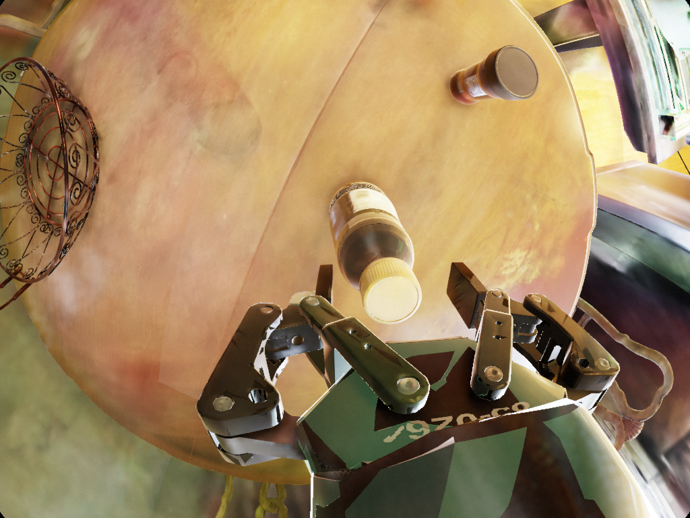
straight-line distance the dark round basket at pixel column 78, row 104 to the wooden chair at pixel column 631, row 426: 148.9 cm.
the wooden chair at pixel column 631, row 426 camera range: 49.5 cm.
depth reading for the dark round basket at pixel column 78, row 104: 24.9 cm.
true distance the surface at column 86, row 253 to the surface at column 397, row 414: 51.2 cm.
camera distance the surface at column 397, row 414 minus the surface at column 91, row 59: -16.5 cm.
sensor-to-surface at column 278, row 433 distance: 7.0 cm.
